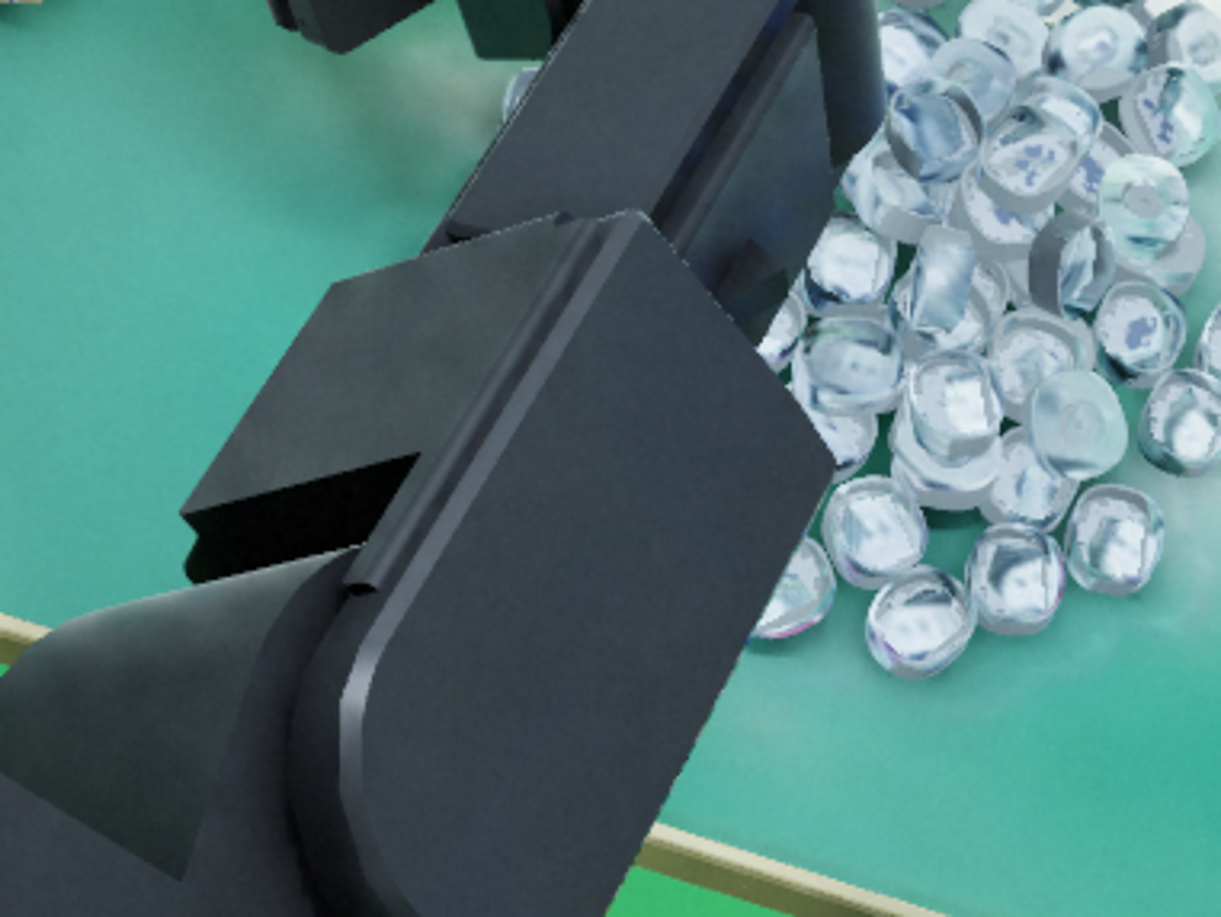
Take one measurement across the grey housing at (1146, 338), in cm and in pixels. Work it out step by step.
True size ≈ 2.7 cm
Endpoints: (1096, 314), (1179, 355)
Apparent size = √((1179 − 1096)² + (355 − 314)²) = 93 px
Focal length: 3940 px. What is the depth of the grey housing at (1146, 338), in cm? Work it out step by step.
Depth = focal length × true size ÷ apparent size = 3940 × 2.7 ÷ 93 = 114.4 cm
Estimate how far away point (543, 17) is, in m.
0.972
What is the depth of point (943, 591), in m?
1.112
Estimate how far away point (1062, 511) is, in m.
1.126
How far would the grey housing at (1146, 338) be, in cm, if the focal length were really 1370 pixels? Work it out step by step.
Depth = focal length × true size ÷ apparent size = 1370 × 2.7 ÷ 93 = 39.8 cm
